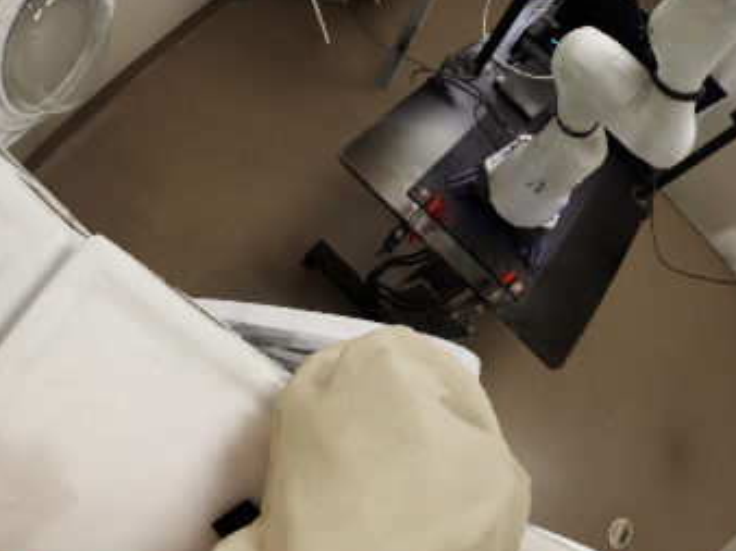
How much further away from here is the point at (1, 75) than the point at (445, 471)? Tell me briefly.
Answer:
The point at (1, 75) is farther by 63.3 cm.
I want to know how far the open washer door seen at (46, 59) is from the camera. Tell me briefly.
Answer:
The depth is 92.7 cm.
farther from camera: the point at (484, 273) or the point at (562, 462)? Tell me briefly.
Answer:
Looks like the point at (562, 462).
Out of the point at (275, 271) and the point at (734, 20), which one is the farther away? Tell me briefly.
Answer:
The point at (275, 271) lies farther out.
